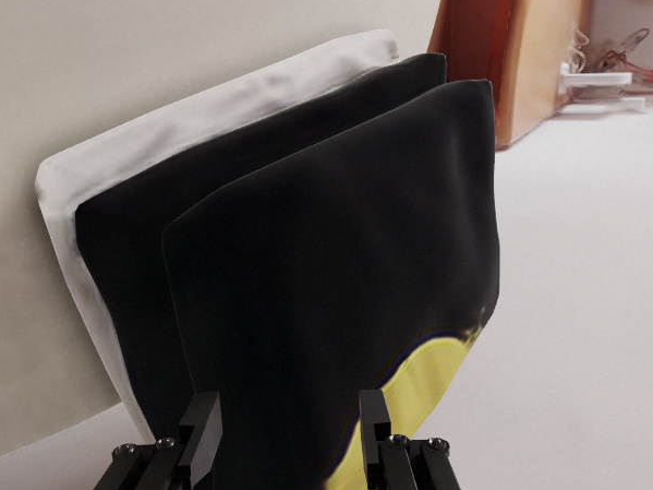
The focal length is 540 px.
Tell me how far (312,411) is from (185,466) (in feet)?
0.218

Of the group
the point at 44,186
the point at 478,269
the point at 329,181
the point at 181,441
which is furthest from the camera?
the point at 478,269

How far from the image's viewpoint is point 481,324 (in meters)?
0.336

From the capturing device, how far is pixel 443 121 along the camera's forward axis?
0.924 feet

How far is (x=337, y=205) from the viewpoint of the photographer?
199 millimetres

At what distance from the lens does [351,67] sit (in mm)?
318

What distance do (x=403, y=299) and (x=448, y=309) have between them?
5.5 centimetres

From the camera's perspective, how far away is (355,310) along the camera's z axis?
210 mm

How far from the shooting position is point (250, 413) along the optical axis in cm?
18.6

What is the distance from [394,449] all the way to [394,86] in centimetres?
21.9

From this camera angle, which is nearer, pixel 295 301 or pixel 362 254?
pixel 295 301

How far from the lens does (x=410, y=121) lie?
0.872 ft

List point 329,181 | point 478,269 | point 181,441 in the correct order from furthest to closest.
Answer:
point 478,269 > point 329,181 > point 181,441

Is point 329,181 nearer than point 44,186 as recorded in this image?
No

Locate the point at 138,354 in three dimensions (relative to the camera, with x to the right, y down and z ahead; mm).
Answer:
(-66, 38, 192)

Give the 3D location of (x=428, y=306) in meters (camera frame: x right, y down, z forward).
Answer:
(0.049, 0.029, 0.261)

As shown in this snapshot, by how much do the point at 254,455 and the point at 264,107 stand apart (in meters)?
0.153

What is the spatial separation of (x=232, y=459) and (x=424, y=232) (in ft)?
0.419

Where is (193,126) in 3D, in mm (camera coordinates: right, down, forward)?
(-54, -48, 222)

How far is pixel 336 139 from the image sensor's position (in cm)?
23.7

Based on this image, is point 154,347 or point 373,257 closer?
point 154,347

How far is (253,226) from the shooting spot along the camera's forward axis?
174mm

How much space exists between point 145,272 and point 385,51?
24.1 cm
